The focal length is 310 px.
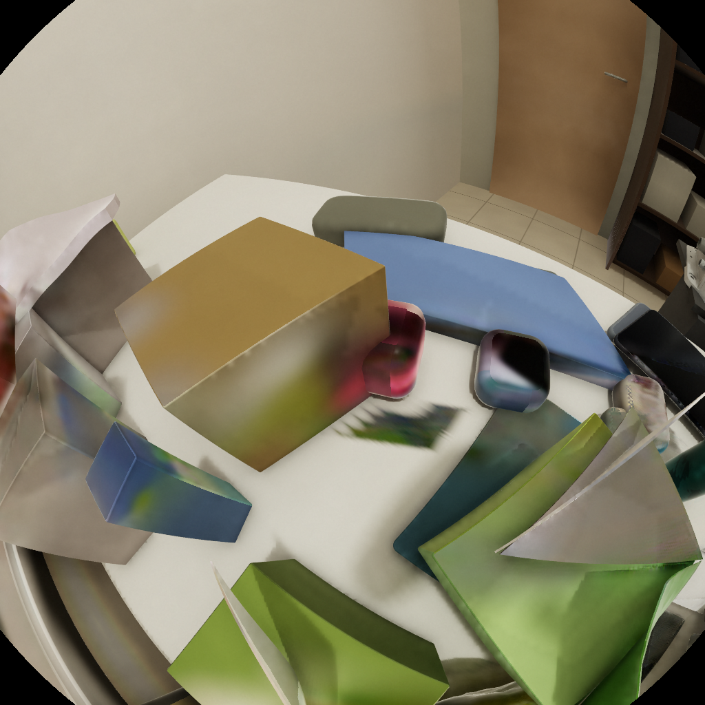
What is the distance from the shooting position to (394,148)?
47.01 inches

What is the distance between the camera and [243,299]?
154 mm

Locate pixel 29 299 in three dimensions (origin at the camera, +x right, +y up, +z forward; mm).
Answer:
(-307, 51, 175)

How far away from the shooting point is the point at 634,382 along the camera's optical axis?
18.3cm

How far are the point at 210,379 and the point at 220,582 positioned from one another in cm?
8.6

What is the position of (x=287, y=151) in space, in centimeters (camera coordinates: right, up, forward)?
(-20.3, 62.8, 80.8)

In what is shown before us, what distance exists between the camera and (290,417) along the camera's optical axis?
192mm

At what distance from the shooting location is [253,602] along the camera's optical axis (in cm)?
10.9

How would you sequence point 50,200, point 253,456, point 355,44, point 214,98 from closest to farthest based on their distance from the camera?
point 253,456
point 50,200
point 214,98
point 355,44

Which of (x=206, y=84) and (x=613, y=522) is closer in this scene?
(x=613, y=522)

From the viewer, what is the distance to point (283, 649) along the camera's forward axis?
94 millimetres

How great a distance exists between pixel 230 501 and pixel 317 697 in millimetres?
132

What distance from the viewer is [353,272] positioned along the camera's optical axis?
0.153 meters

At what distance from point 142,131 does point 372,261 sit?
730 millimetres

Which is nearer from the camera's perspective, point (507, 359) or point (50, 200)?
point (507, 359)

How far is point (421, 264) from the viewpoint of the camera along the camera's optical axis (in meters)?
0.285

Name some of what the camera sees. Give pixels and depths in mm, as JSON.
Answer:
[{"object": "blue carton", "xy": [152, 476], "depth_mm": 112}, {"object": "red container", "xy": [406, 320], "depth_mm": 207}, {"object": "green carton", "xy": [553, 570], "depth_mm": 84}, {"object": "brown carton", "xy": [286, 345], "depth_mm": 148}, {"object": "rounded square case", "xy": [504, 381], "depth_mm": 204}]

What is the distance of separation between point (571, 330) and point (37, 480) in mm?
397
